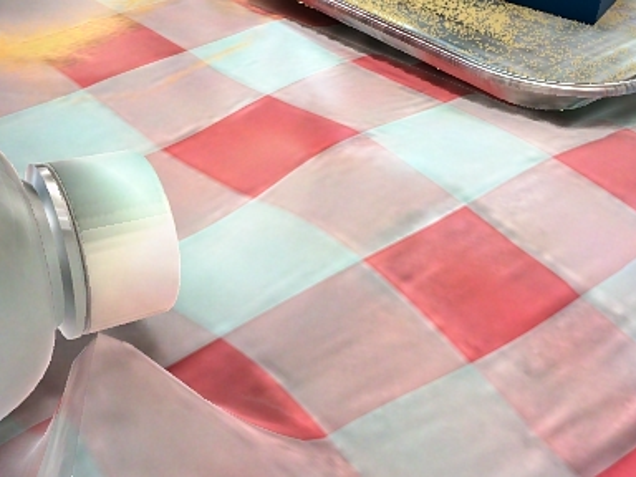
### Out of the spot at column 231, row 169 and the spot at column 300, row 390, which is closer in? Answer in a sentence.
Between the spot at column 300, row 390 and the spot at column 231, row 169, the nearer to the camera turns out to be the spot at column 300, row 390.

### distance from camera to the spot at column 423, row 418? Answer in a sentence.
The z-distance from the camera to the spot at column 423, row 418 is 165 millimetres.

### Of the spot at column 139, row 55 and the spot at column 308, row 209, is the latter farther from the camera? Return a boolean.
False

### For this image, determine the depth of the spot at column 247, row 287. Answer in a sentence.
The camera is separated from the spot at column 247, row 287 by 192 millimetres.

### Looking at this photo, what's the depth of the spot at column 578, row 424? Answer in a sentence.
The spot at column 578, row 424 sits 172 millimetres from the camera.

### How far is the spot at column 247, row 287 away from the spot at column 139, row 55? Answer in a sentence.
The distance of the spot at column 247, row 287 from the spot at column 139, row 55 is about 128 millimetres.

